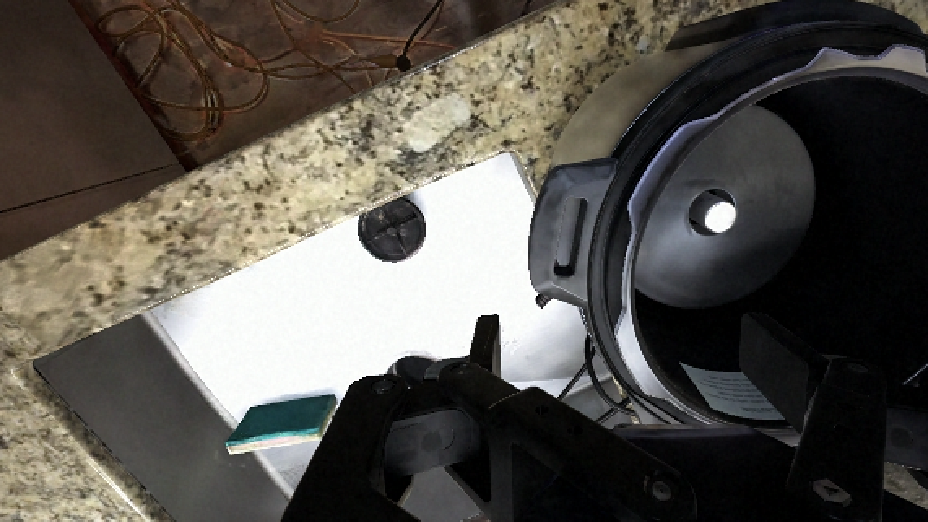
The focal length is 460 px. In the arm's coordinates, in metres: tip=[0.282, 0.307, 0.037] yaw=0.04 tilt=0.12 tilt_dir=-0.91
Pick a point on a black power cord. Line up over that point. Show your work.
Black power cord: pixel (618, 408)
Spot straight below the gripper: (580, 265)
Error right in the picture ≈ 0.081 m
Error up in the picture ≈ -0.236 m
Picture right, in the arm's axes = (cos(yaw), sin(yaw)) = (cos(0.04), sin(0.04)) = (0.999, 0.040)
Picture up, in the arm's axes = (-sin(yaw), cos(yaw)) = (-0.040, 0.999)
Move = error right * picture right + error up * picture up = 0.081 * (0.999, 0.040) + (-0.236) * (-0.040, 0.999) = (0.090, -0.233) m
Target = tip + move = (0.282, 0.307) + (0.090, -0.233) = (0.372, 0.074) m
Length of the move = sqrt(0.090^2 + (-0.233)^2) = 0.250 m
Lined up already (within 0.02 m)? 0.250 >= 0.02, so no
